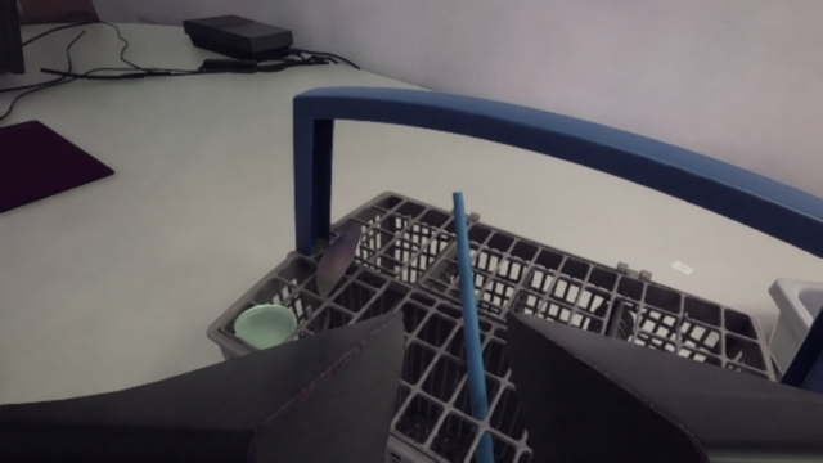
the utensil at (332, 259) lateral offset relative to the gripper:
Left: 54mm.
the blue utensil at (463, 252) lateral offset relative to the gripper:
Right: 4mm.
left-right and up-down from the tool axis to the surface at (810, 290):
Right: 272mm; down: 63mm.
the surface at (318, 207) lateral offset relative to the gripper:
Left: 71mm.
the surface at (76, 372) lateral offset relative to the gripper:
Left: 260mm.
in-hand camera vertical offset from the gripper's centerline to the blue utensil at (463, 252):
Up: 7mm.
